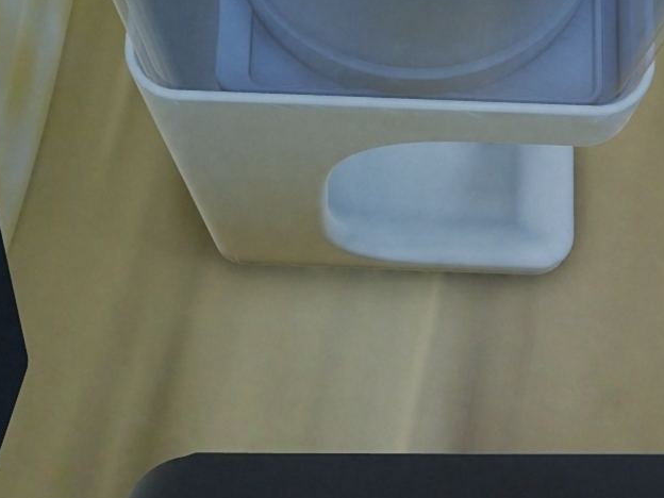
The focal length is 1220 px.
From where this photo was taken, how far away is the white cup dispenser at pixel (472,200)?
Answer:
approximately 443 millimeters
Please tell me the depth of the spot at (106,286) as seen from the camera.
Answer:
approximately 445 millimeters
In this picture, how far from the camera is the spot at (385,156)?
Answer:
approximately 443 millimeters
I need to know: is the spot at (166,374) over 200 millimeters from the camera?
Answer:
yep
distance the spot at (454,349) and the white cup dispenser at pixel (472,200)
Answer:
approximately 55 millimeters
